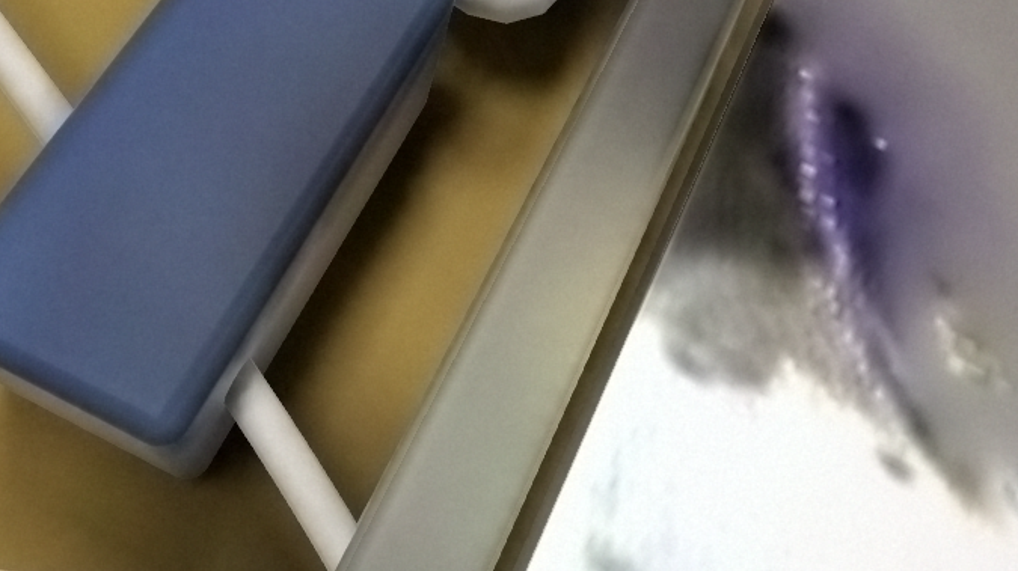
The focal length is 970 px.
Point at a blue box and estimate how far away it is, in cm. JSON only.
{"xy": [214, 146], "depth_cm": 14.2}
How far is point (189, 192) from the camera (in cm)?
13.9
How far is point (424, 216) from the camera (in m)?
0.192
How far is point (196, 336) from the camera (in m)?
0.131
